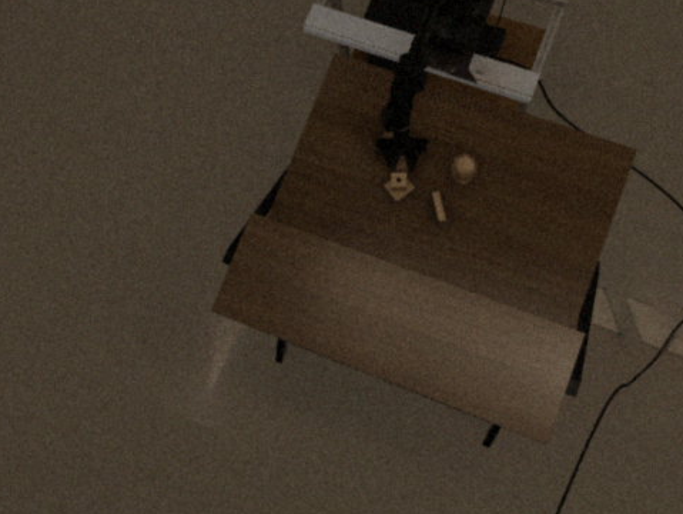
As far as I can tell, point column 409, row 246 is 5.4 feet from the camera.
Measured from the camera, point column 358, row 254 is 4.9 feet away.
The distance of point column 481, row 232 from point column 358, row 254 is about 0.9 feet.
